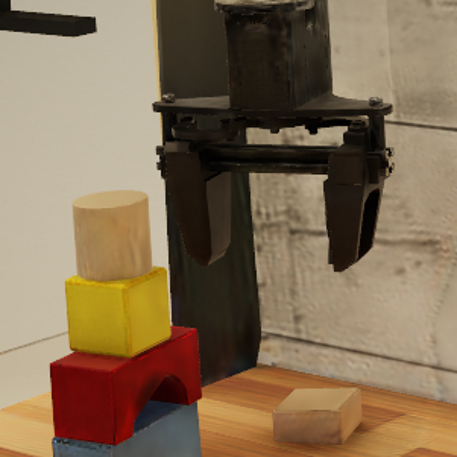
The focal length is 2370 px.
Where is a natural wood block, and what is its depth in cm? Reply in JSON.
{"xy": [313, 419], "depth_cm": 96.4}
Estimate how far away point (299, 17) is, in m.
0.937
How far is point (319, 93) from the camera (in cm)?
95.9
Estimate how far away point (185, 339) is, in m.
0.929
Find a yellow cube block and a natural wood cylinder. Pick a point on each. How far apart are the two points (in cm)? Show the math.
Yellow cube block: pixel (140, 307), depth ~ 90.2 cm
Natural wood cylinder: pixel (111, 234), depth ~ 89.6 cm
Offset in the image plane ~ 3.0 cm
Depth offset = 90.2 - 89.6 = 0.6 cm
Straight-line distance = sqrt(offset in the image plane**2 + depth offset**2) = sqrt(3.0**2 + 0.6**2) = 3.1 cm
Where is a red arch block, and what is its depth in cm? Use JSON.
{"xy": [105, 387], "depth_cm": 88.8}
